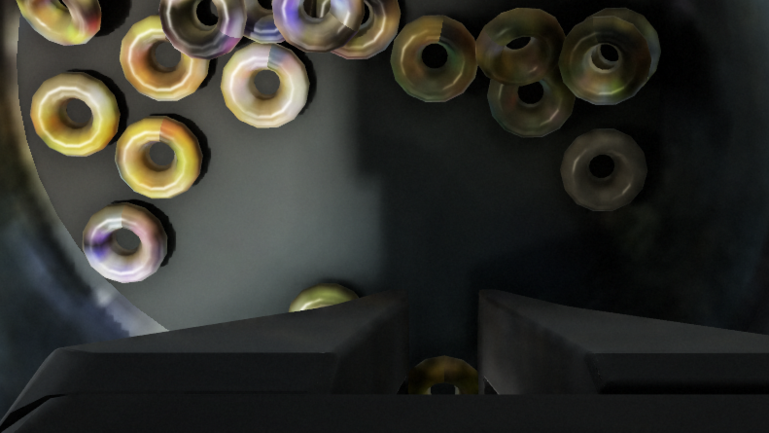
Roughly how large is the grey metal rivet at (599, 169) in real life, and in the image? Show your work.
True span ≈ 1.1 cm
Opposite edges: (559, 169), (647, 169)
Span in the image = 647 − 559 = 88 px
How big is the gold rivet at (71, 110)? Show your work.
True span ≈ 1.1 cm
Opposite edges: (45, 80), (104, 146)
Span in the image = √((104 − 45)² + (146 − 80)²) = 89 px
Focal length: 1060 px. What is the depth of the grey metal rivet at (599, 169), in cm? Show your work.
Distance = focal length × true span / span in the image = 1060 × 1.1 / 88 = 13.2 cm
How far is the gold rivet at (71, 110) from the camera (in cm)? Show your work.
Distance = focal length × true span / span in the image = 1060 × 1.1 / 89 = 13.1 cm
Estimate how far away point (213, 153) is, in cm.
14.1
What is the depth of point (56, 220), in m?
0.143
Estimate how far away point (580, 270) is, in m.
0.145
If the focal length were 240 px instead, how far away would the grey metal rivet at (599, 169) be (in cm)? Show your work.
Distance = focal length × true span / span in the image = 240 × 1.1 / 88 = 3.0 cm
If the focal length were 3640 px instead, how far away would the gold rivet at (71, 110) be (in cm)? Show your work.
Distance = focal length × true span / span in the image = 3640 × 1.1 / 89 = 45.0 cm
